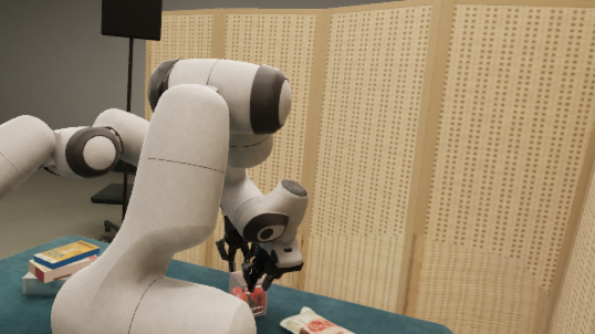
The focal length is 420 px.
In the depth comparison of the point at (523,145) and the black stand at (119,12), the closer one is the point at (523,145).
In the depth comparison of the point at (186,52) and the point at (263,148), the closer one is the point at (263,148).
In the depth comparison of the point at (243,89) and the point at (444,169), the closer one is the point at (243,89).
The point at (400,27) lies at roughly 1.5m from the camera.
The vector from the point at (444,169) to the black stand at (119,12) has a length of 1.5m.
In this image, the depth of the point at (413,290) is roughly 1.6m.
